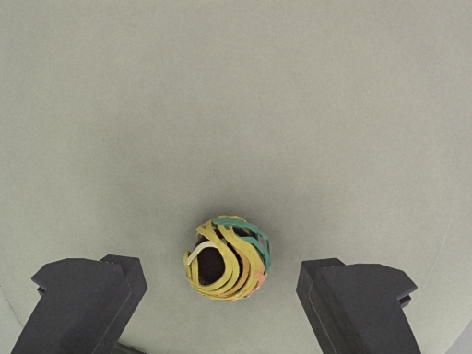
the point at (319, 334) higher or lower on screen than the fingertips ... Lower.
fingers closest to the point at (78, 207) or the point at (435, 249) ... The point at (78, 207).
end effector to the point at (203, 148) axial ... 1.0 inches.
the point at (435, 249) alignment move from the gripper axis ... Right by 5.3 inches, down by 0.5 inches.
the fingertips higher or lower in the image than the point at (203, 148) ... Lower.
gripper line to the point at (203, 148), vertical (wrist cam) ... Up by 1.7 inches.
